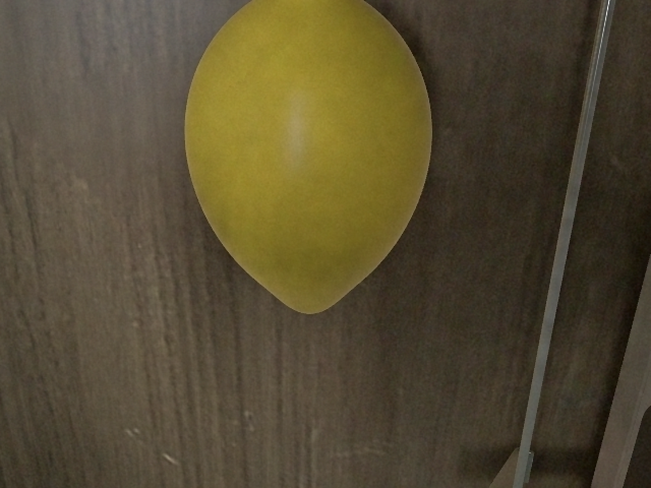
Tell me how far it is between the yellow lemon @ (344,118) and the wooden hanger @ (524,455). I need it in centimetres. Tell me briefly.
Taking depth into account, the yellow lemon @ (344,118) and the wooden hanger @ (524,455) are 14.1 cm apart.
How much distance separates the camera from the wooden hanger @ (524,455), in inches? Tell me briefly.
The wooden hanger @ (524,455) sits 9.5 in from the camera.
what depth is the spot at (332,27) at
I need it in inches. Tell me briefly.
The z-distance from the camera to the spot at (332,27) is 6.2 in.
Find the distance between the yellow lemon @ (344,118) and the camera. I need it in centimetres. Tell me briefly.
The yellow lemon @ (344,118) is at a depth of 15.5 cm.
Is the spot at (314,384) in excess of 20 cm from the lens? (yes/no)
Yes.
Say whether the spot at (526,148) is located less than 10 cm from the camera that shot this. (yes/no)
No.
